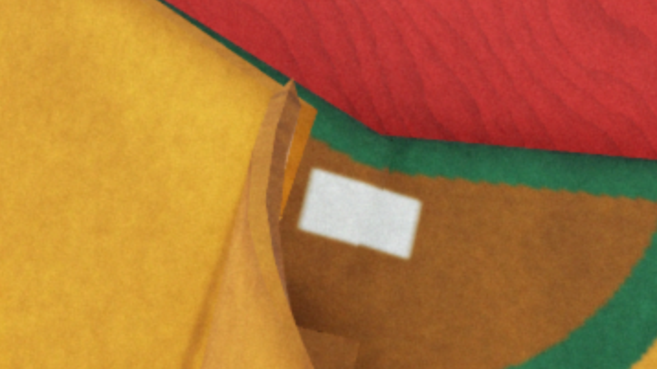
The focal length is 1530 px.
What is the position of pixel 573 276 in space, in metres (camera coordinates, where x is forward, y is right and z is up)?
(0.322, 0.051, -0.019)

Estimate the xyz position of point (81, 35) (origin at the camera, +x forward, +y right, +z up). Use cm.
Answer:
(24.5, -4.0, 2.4)

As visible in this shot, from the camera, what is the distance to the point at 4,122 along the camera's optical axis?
25.5cm

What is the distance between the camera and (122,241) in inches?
8.85

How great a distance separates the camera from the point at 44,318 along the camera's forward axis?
233mm

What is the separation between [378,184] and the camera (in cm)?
30.9

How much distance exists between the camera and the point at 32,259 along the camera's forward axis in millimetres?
240

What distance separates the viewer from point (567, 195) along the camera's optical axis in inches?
12.77

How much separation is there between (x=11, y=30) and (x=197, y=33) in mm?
49

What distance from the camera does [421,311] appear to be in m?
0.309

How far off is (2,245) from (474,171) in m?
0.110

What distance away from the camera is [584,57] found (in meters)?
0.339

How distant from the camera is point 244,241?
160mm

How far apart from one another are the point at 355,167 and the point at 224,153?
0.306 feet

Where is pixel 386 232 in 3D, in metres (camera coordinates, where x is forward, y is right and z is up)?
(0.309, 0.012, -0.010)
